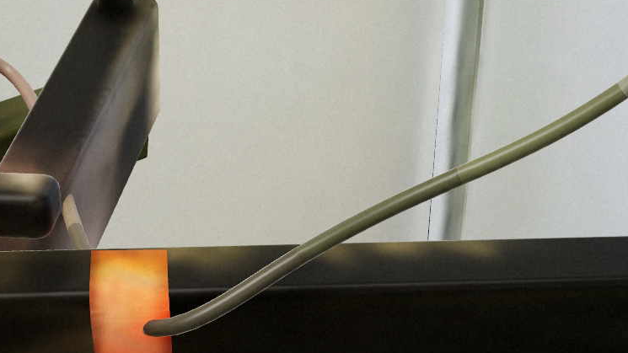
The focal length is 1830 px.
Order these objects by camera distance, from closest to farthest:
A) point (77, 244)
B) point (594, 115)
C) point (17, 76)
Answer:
point (594, 115) → point (77, 244) → point (17, 76)

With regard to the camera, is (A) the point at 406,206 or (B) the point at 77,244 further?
(B) the point at 77,244

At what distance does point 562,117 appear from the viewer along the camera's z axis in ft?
1.183

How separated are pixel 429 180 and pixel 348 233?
20mm

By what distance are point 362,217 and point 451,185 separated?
0.019 m

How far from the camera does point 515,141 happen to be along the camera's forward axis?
0.362 metres

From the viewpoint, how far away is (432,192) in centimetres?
36.3

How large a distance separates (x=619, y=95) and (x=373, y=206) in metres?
0.053

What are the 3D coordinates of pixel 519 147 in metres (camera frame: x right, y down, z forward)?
(0.040, -0.006, 0.361)

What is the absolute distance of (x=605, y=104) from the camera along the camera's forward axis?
358 mm

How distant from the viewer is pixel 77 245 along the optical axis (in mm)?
428

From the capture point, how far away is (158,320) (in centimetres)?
37.3

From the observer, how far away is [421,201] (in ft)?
1.196

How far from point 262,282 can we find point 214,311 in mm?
11

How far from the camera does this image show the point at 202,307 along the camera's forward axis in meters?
0.369

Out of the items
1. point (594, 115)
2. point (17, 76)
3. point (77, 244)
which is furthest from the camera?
point (17, 76)

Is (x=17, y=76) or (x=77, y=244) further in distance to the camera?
(x=17, y=76)

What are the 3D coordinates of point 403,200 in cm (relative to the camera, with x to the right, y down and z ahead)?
(1.8, 0.5, 36.4)

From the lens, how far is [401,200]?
36.4 cm

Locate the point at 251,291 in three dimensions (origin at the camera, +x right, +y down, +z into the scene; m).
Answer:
(-0.013, 0.023, 0.369)

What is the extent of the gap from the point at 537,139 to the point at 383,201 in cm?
3.3

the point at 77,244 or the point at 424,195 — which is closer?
the point at 424,195
